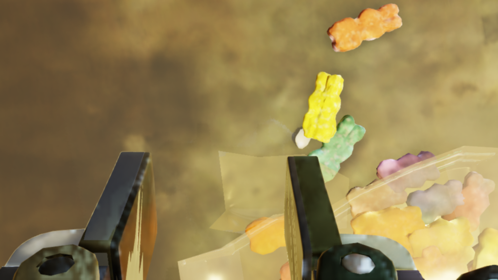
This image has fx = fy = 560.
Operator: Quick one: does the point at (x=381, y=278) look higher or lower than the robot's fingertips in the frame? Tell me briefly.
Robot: In the frame, the point at (x=381, y=278) appears lower than the robot's fingertips.
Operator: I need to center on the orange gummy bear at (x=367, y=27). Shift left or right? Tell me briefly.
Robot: Hmm, right.
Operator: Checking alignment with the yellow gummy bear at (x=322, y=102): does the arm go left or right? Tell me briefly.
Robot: Right, I think.
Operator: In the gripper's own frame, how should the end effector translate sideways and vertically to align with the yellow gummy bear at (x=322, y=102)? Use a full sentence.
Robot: The gripper should go 0.035 m to the right and 0.013 m down.
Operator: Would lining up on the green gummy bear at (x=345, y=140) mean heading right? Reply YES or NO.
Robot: YES
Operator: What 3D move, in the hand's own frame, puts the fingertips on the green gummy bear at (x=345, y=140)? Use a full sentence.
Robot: It's 0.045 m to the right, 0.028 m down and 0.093 m forward.
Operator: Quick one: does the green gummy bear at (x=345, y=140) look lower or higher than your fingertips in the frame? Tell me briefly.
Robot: The green gummy bear at (x=345, y=140) is higher in the frame.
